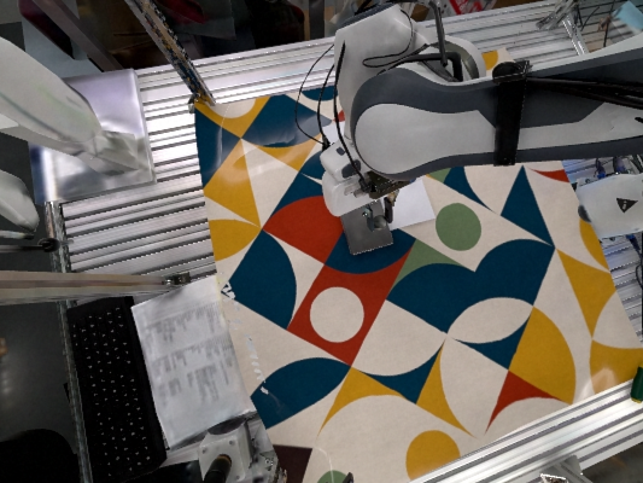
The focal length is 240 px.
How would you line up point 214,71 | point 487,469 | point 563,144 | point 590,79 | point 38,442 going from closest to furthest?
point 590,79 → point 563,144 → point 487,469 → point 214,71 → point 38,442

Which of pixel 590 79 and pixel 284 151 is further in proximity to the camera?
pixel 284 151

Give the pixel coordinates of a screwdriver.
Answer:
(638, 383)

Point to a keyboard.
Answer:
[94,324]

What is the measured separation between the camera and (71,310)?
0.541 metres

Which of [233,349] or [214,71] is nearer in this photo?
[233,349]

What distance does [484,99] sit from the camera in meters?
0.162

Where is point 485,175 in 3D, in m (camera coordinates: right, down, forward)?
(0.436, -0.172, 0.600)

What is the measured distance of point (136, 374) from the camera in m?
0.516

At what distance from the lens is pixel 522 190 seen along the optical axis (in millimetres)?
595

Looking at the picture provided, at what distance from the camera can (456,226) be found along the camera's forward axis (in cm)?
58.1

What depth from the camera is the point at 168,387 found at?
0.527 meters

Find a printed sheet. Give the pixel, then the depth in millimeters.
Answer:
(191, 387), 524 millimeters

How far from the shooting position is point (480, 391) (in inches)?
20.51

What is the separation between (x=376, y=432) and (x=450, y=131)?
0.594 m

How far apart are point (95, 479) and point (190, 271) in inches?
15.75

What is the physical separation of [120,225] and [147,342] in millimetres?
269

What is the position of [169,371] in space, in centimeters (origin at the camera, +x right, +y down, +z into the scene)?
(-30.3, 26.6, 53.1)

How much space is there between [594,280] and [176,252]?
1008 mm

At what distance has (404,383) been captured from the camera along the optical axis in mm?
526
